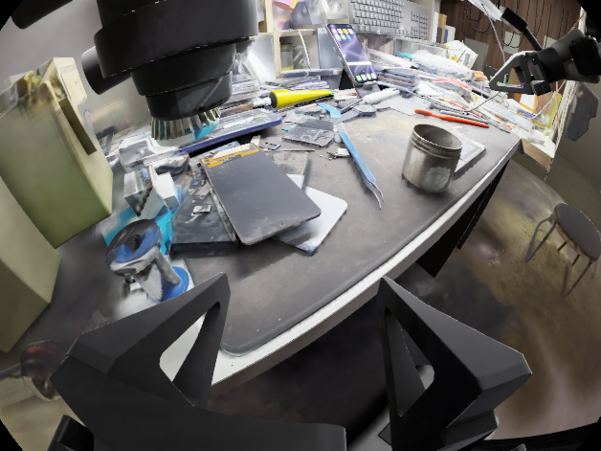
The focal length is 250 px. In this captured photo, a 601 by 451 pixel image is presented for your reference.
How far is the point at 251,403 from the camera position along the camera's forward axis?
2.666 ft

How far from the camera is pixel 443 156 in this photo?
205 millimetres

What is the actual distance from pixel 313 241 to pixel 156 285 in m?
0.123

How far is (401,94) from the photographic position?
0.485m

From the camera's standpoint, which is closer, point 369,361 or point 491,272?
point 369,361

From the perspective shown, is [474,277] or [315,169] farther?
[474,277]

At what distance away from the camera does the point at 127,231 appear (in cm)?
13.6

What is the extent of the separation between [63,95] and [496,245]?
1985 millimetres

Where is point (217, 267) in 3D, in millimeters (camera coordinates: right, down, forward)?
(-66, 34, 186)

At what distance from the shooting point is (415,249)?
201 mm

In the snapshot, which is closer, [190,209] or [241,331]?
[241,331]

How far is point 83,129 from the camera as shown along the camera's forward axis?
7.12 inches

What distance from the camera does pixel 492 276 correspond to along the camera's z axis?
3.796 ft

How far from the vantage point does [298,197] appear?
21.4cm

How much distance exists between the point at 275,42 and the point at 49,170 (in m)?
0.461

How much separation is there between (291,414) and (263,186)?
96.7 cm

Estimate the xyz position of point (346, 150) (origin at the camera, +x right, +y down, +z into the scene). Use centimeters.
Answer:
(5.8, -9.4, 29.5)
